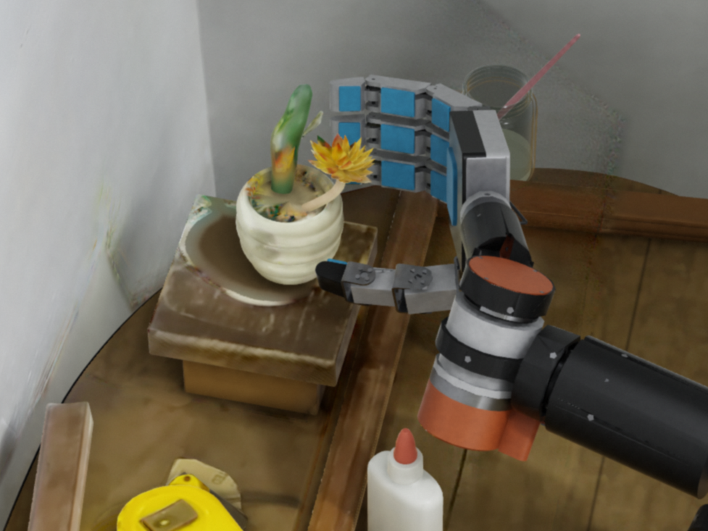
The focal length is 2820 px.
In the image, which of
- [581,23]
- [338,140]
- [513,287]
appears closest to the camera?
[513,287]

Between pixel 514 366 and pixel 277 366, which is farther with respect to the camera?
pixel 277 366

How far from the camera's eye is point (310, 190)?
92.64 inches

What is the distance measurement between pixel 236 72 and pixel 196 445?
0.682 meters

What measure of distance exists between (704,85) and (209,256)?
655mm

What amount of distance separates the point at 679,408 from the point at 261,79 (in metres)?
1.041

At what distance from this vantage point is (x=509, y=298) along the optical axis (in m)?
2.045

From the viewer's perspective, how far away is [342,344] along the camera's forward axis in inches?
91.76

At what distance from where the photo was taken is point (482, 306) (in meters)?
2.053

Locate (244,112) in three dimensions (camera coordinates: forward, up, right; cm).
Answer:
(299.8, 16.2, -11.6)

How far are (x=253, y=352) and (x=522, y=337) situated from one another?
33.6 centimetres

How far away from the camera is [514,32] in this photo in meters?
2.822

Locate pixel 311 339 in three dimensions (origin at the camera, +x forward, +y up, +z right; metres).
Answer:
(2.328, -0.061, -0.035)

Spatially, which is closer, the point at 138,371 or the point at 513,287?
the point at 513,287

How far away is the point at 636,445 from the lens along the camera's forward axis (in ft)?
6.625

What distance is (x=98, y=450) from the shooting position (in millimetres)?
2367

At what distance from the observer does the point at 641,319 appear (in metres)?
2.473
